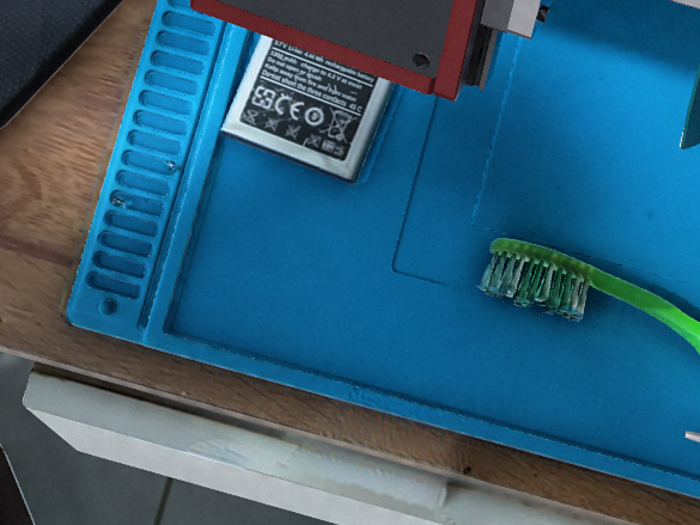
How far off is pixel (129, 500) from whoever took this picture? 1400 mm
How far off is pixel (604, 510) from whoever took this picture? 578 mm
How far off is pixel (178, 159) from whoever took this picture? 591 mm
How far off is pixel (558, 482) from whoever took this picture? 579 mm
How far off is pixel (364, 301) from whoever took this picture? 586 mm
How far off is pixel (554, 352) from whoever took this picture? 584 mm
